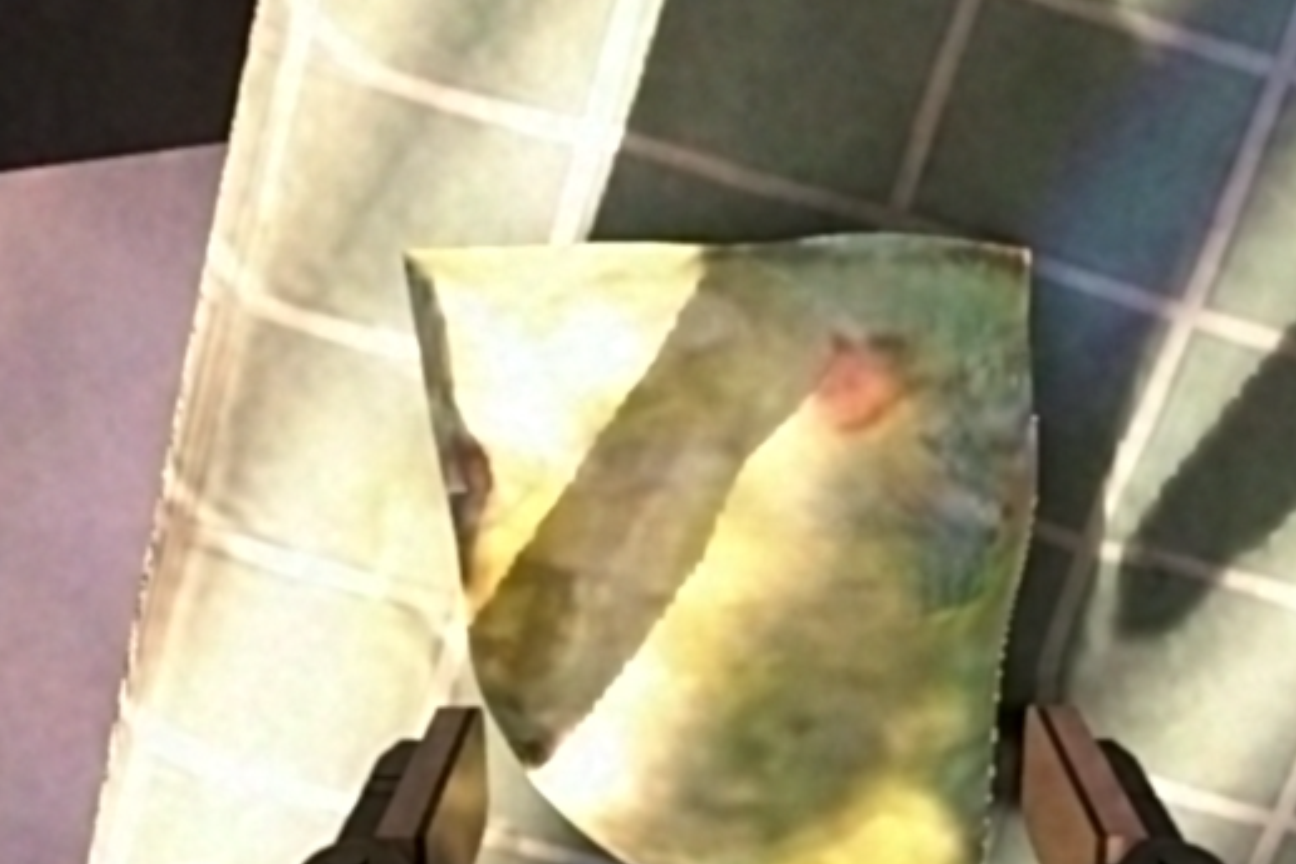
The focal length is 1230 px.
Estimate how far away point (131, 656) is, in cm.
20.7
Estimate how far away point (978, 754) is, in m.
0.194
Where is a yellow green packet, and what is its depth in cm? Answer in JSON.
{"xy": [732, 458], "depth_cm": 17.1}
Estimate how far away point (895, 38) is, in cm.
17.9
